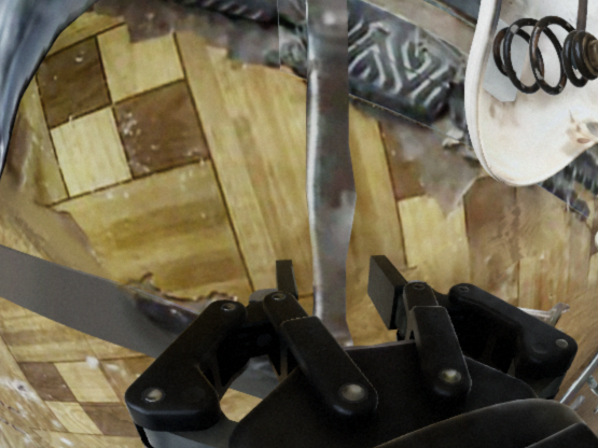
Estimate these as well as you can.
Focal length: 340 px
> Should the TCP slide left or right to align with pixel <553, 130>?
right
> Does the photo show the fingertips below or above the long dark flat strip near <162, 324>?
above
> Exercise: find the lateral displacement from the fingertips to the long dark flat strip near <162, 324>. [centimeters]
9.9 centimeters to the left
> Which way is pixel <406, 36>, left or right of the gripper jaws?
right
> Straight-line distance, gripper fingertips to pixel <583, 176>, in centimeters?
21.6 centimeters
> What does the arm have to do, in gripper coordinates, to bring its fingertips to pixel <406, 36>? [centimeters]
4.4 centimeters to the right; 12.8 centimeters up; 1.8 centimeters forward
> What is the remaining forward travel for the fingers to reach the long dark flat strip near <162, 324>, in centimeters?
1.8 centimeters
